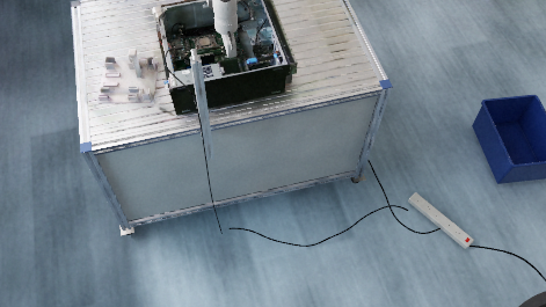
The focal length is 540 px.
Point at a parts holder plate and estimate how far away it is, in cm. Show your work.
Pixel: (123, 80)
Opposite edges: (102, 74), (156, 80)
Size in pixels = √((156 - 102)² + (80 - 74)²) = 54 px
Physical size ≈ 22.1 cm
Distance = focal length · physical size / size in pixels = 540 · 22.1 / 54 = 221.0 cm
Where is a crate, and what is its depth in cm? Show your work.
Pixel: (525, 151)
Opposite edges: (502, 97), (537, 179)
Size in pixels = √((537 - 502)² + (179 - 97)²) = 89 px
Physical size ≈ 44.5 cm
Distance = focal length · physical size / size in pixels = 540 · 44.5 / 89 = 270.0 cm
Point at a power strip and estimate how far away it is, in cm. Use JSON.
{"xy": [452, 232], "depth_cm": 256.0}
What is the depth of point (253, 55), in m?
2.173
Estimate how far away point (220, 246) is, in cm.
257.2
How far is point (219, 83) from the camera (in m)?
1.926
